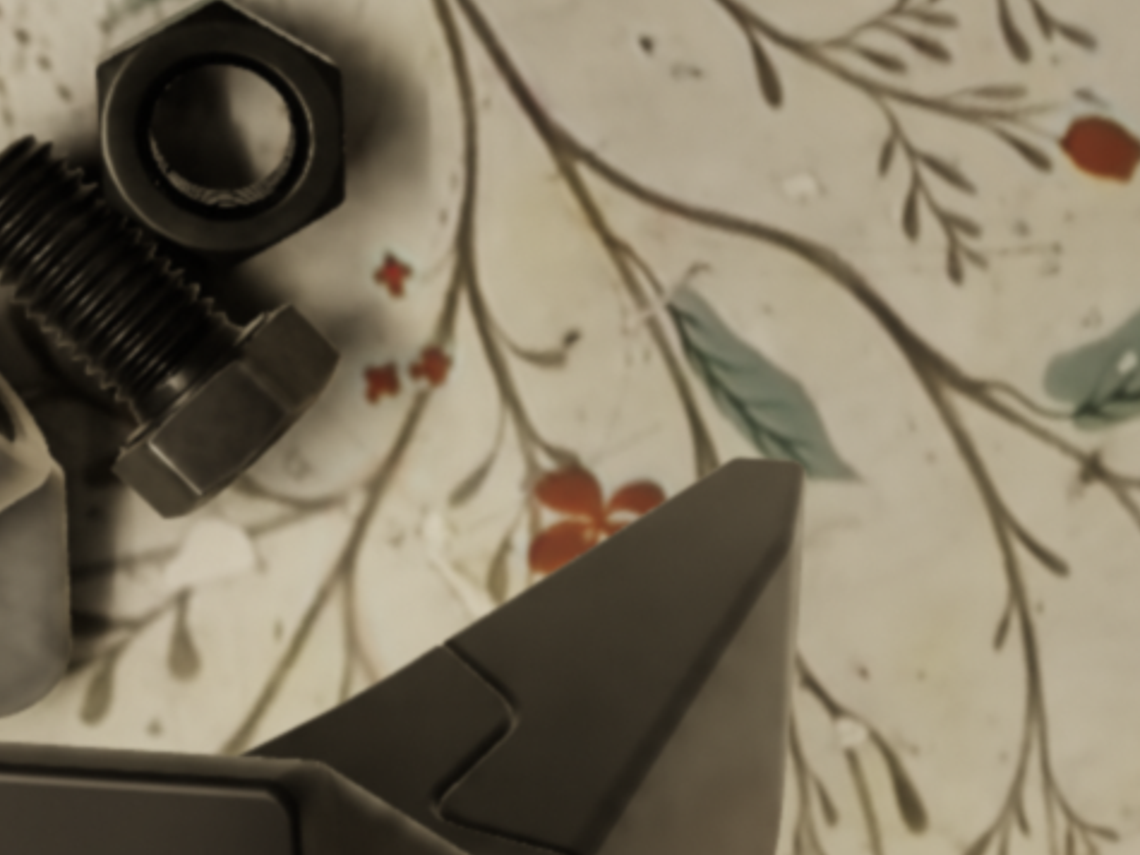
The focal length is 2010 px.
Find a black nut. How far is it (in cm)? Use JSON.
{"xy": [171, 42], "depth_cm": 17.5}
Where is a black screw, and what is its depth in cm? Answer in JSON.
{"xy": [176, 464], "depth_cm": 17.7}
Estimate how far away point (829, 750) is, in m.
0.229
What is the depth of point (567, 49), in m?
0.198
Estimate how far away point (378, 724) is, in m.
0.070
